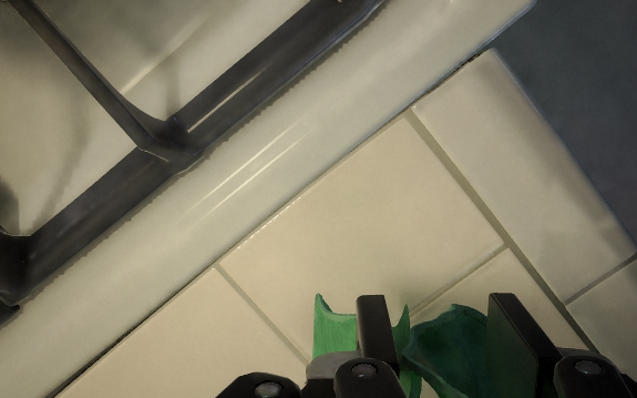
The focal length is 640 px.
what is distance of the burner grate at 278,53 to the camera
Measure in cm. 27.0 centimeters
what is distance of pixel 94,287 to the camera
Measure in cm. 31.2 centimeters
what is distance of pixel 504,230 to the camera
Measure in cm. 29.5 centimeters
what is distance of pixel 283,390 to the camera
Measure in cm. 11.5 centimeters
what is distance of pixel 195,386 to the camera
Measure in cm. 31.6 centimeters
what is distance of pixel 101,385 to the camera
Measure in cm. 31.6 centimeters
